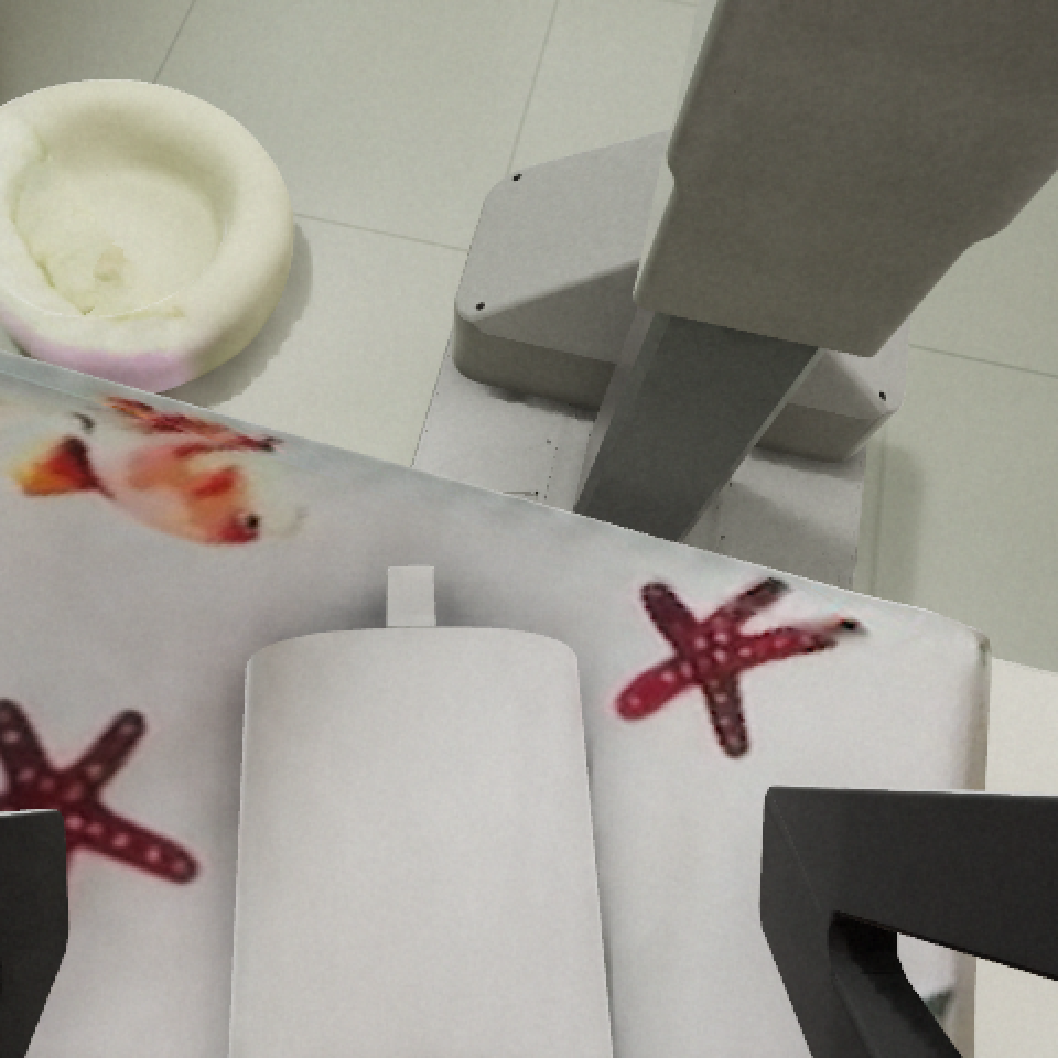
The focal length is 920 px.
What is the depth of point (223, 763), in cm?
13.1
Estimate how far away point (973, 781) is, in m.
0.131
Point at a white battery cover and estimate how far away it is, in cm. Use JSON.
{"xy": [389, 774], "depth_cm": 11.6}
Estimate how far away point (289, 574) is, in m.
0.142
